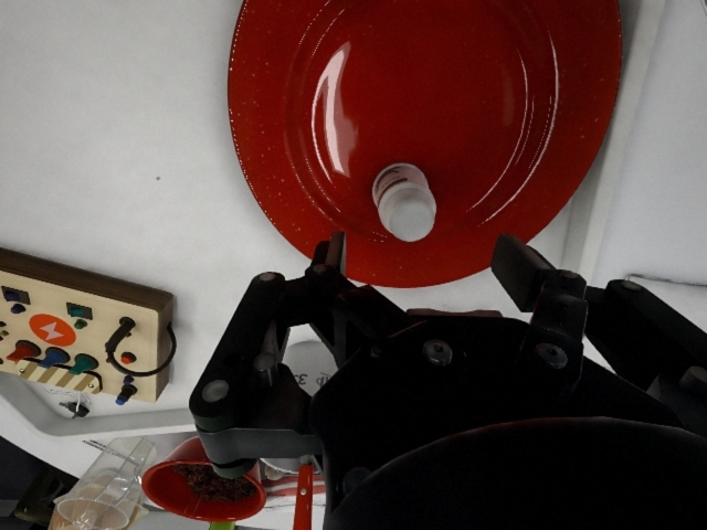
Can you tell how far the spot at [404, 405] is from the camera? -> 0.069 m.
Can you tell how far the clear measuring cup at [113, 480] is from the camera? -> 0.361 m.
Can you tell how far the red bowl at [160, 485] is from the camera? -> 0.430 m.
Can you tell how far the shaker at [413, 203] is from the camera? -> 0.188 m.
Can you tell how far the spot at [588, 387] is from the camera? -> 0.075 m.
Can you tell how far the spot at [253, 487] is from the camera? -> 0.455 m.
